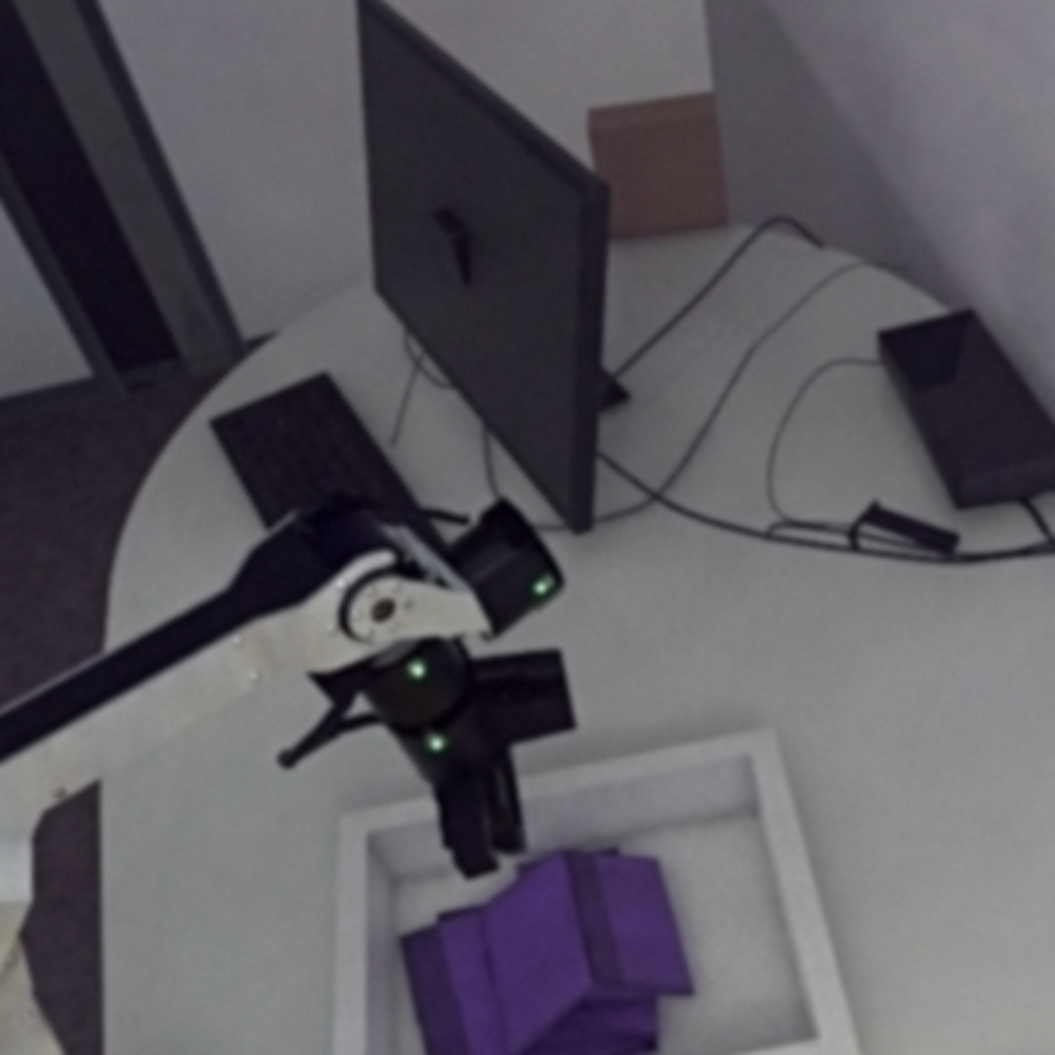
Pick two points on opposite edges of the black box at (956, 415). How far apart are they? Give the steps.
Actual size ≈ 11.9 cm
Edge pixels: (919, 434), (1025, 381)
Size in pixels = √((1025 - 919)² + (434 - 381)²) = 119 px
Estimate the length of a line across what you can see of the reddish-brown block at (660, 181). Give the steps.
Actual size ≈ 15.8 cm
Edge pixels: (649, 99), (668, 232)
Size in pixels = √((668 - 649)² + (232 - 99)²) = 134 px
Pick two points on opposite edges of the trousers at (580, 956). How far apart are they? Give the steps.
Actual size ≈ 20.6 cm
Edge pixels: (412, 1003), (679, 930)
Size in pixels = √((679 - 412)² + (1003 - 930)²) = 277 px
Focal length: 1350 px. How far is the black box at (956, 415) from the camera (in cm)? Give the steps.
Depth = focal length · actual size / size in pixels = 1350 · 11.9 / 119 = 135.0 cm
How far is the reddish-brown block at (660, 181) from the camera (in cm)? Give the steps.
Depth = focal length · actual size / size in pixels = 1350 · 15.8 / 134 = 159.2 cm
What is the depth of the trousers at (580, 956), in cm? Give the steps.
Depth = focal length · actual size / size in pixels = 1350 · 20.6 / 277 = 100.4 cm
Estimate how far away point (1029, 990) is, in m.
0.958
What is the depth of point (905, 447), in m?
1.375
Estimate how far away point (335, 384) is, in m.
1.569
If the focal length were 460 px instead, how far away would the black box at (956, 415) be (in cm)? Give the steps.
Depth = focal length · actual size / size in pixels = 460 · 11.9 / 119 = 46.0 cm
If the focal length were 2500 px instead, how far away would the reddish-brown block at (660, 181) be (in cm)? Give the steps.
Depth = focal length · actual size / size in pixels = 2500 · 15.8 / 134 = 294.8 cm
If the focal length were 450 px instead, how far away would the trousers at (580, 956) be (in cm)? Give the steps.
Depth = focal length · actual size / size in pixels = 450 · 20.6 / 277 = 33.5 cm
